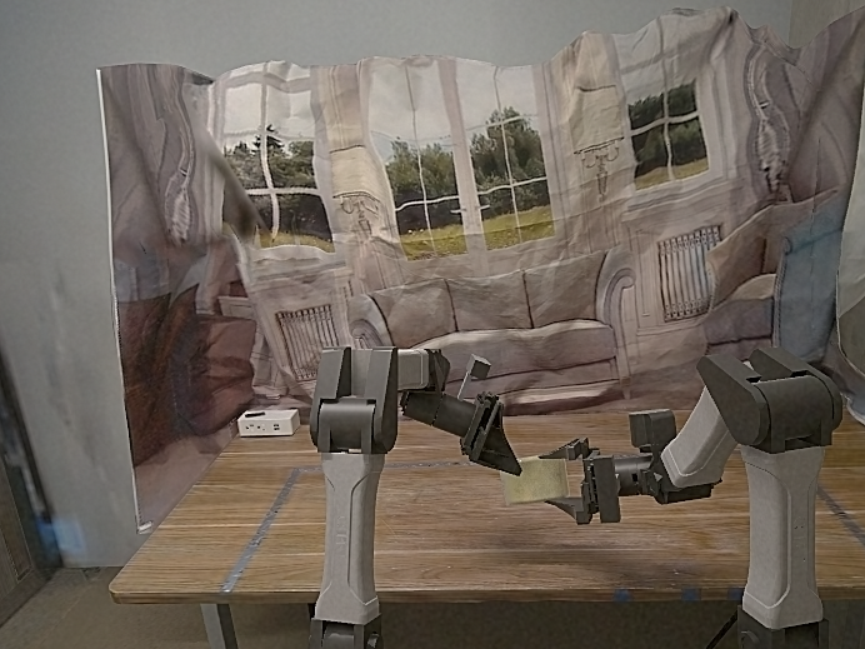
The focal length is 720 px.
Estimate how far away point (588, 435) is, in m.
1.663
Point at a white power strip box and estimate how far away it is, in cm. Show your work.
Pixel: (250, 427)
Edge pixels: (237, 424), (299, 422)
Span in the image = √((299 − 237)² + (424 − 422)²) = 62 px
True span ≈ 15.5 cm
Distance = focal length × true span ÷ span in the image = 720 × 15.5 ÷ 62 = 180.0 cm
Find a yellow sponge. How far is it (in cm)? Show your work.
Pixel: (549, 474)
Edge pixels: (501, 484), (567, 474)
Span in the image = √((567 − 501)² + (484 − 474)²) = 67 px
True span ≈ 10.5 cm
Distance = focal length × true span ÷ span in the image = 720 × 10.5 ÷ 67 = 112.8 cm
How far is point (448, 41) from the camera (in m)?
2.231
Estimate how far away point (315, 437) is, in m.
0.850
